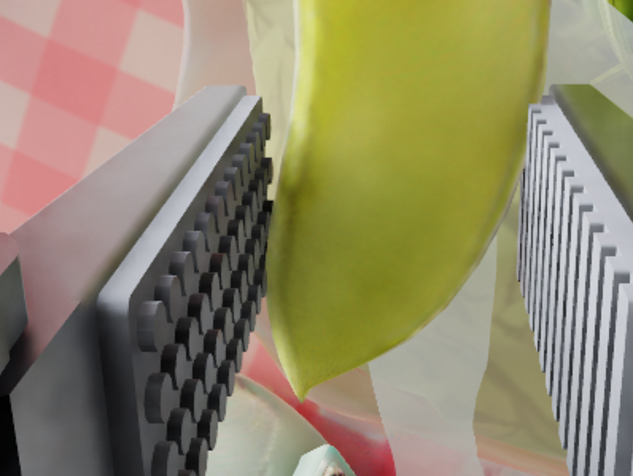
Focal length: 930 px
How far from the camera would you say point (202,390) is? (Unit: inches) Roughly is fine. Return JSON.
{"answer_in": 3}
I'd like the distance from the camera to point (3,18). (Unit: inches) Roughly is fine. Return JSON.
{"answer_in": 17}
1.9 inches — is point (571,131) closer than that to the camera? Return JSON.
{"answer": false}
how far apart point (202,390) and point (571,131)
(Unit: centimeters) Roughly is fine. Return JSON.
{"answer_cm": 4}
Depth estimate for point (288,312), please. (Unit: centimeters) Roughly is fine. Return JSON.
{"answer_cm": 10}
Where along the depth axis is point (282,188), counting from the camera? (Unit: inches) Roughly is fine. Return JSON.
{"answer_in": 4}
